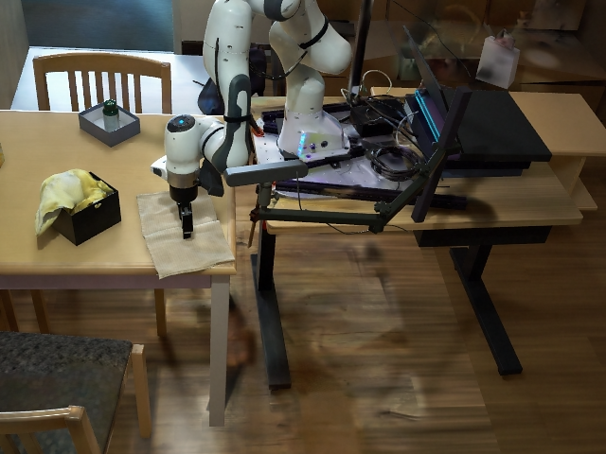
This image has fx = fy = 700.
the blue grey box at (85,118) vs pixel (265,188) depth delta = 77 cm
range to the yellow cloth at (62,193) = 183 cm
front-most of the chair at (109,62), the black box at (64,224) = the black box
farthest of pixel (157,403) and pixel (546,123) = pixel (546,123)
distant one of pixel (93,123), pixel (330,366) = pixel (330,366)
